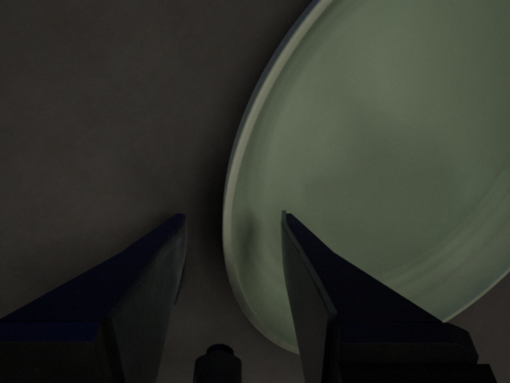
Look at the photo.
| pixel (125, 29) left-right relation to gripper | left |
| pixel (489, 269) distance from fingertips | 6 inches |
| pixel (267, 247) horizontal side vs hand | right |
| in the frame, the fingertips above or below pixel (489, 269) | above |
